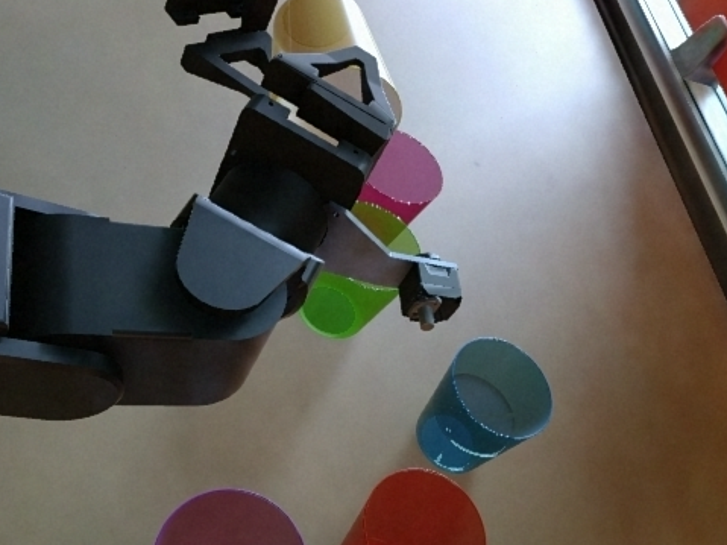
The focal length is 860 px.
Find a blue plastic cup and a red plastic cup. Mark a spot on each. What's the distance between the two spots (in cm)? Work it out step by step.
Blue plastic cup: pixel (478, 427), depth ≈ 55.4 cm
Red plastic cup: pixel (431, 530), depth ≈ 54.2 cm
Gap in the image plane ≈ 7.0 cm
Depth gap = 55.4 − 54.2 = 1.2 cm
Straight-line distance = √(gap in the image plane² + depth gap²) = √(7.0² + 1.2²) = 7.1 cm
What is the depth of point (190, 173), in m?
0.667
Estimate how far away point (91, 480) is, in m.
0.503
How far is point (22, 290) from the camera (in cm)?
32.7
